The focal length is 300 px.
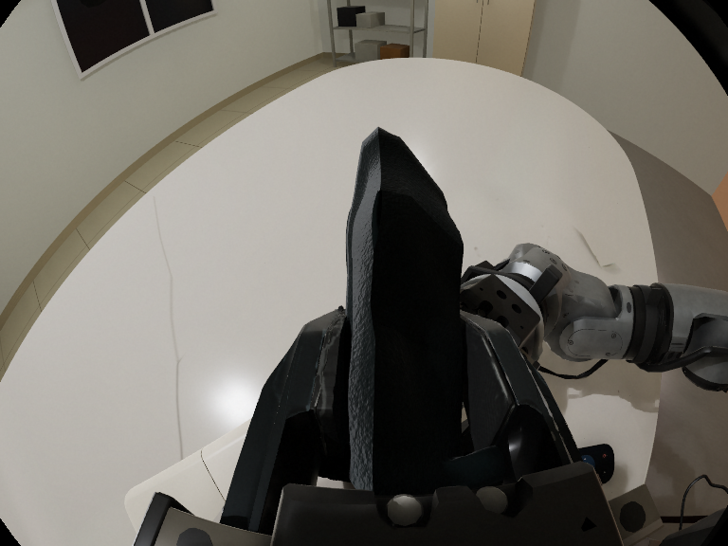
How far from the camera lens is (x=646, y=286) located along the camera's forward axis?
0.159 m

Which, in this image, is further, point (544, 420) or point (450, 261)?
point (450, 261)

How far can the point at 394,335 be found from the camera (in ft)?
0.199

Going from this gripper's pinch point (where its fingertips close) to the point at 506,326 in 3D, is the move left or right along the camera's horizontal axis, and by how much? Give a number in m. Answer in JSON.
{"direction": "right", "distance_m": 0.049}

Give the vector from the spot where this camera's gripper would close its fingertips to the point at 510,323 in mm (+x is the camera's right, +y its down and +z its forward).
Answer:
(51, 7, 14)

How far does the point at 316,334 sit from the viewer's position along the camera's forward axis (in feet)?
0.242

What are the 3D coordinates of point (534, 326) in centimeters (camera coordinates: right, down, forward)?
(7.9, 2.5, 12.4)

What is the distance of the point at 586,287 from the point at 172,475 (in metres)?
0.262

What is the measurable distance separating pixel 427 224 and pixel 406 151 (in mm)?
31

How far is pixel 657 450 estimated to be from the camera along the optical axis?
0.702 meters

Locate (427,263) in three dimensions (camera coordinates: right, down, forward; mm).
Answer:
(16, -3, 76)

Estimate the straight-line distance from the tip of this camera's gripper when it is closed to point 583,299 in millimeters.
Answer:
155

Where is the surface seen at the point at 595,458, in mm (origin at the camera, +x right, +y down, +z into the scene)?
(220, 176, 188)

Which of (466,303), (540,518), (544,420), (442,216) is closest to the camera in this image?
(540,518)

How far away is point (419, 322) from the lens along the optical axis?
0.070 metres

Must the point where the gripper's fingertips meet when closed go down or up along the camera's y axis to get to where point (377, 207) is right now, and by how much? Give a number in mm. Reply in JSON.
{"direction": "up", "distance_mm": 32}

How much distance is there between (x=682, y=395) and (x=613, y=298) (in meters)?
1.617

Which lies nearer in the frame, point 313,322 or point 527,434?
point 527,434

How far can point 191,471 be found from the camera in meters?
0.078

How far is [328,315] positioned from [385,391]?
0.151 feet

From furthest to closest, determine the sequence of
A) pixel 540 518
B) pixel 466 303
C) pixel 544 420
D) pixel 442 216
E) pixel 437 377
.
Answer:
1. pixel 466 303
2. pixel 442 216
3. pixel 437 377
4. pixel 544 420
5. pixel 540 518

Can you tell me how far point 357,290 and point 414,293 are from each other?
1.3 cm

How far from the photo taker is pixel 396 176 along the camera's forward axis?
0.082 m

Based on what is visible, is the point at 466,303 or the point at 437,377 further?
the point at 466,303

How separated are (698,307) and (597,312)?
89 millimetres

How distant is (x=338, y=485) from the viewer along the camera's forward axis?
0.077 m

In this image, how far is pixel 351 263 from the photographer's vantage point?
97 millimetres
